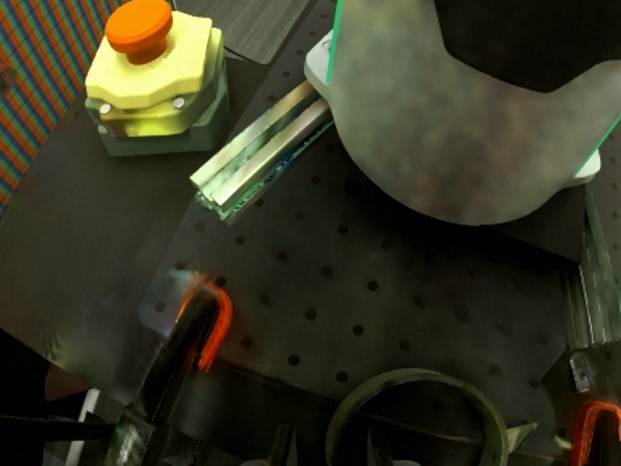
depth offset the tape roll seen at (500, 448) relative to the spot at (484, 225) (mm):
-33
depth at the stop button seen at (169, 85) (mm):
220
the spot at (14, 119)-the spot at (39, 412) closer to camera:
spot at (14, 119)
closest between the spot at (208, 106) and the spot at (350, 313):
spot at (350, 313)
